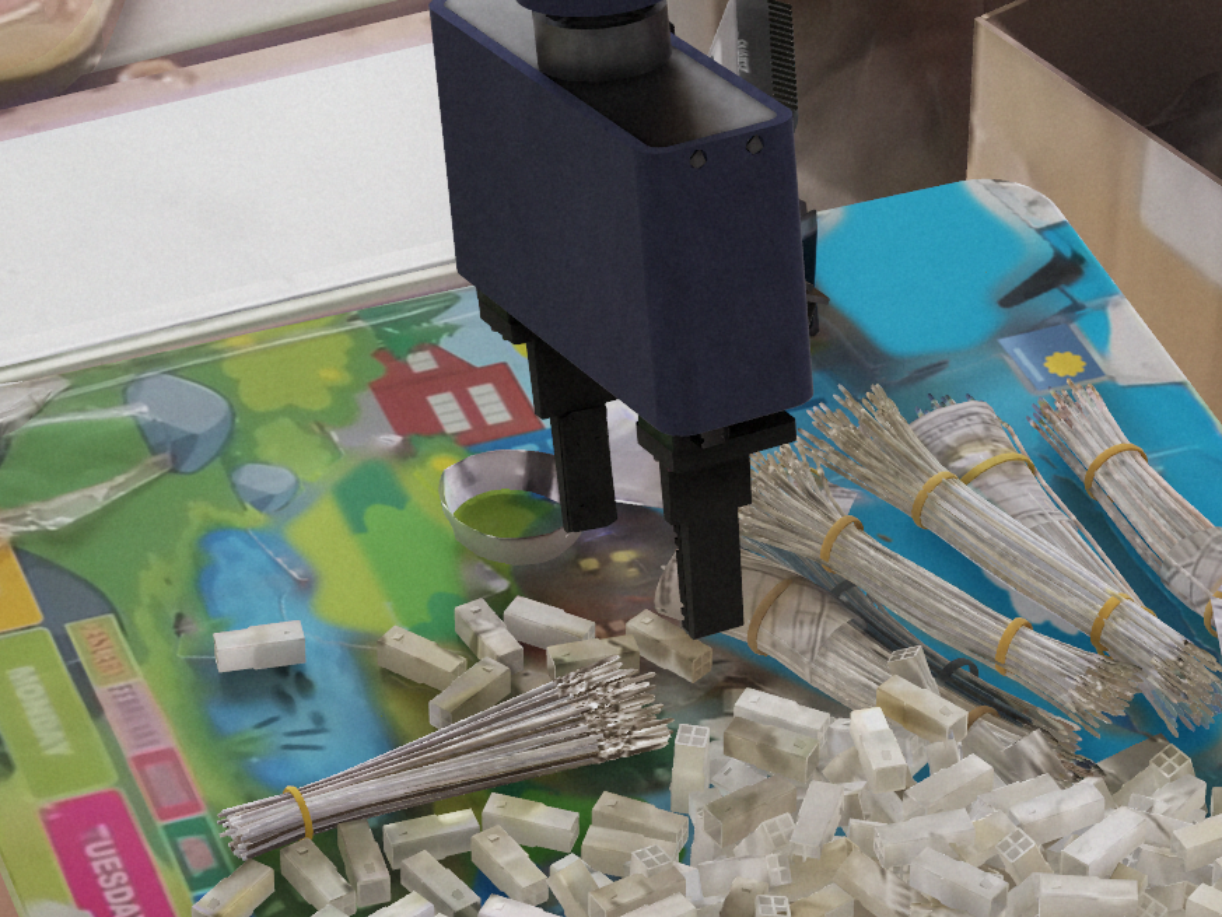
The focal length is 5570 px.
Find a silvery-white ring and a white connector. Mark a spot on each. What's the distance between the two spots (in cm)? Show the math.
Silvery-white ring: at (506, 473), depth ≈ 171.4 cm
White connector: at (939, 868), depth ≈ 151.5 cm
Gap across the image ≈ 16.1 cm
Depth gap = 171.4 - 151.5 = 19.9 cm
Straight-line distance = sqrt(gap across the image^2 + depth gap^2) = sqrt(16.1^2 + 19.9^2) = 25.6 cm
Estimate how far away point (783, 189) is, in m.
1.487
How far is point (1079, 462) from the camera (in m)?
1.713
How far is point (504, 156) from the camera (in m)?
1.560
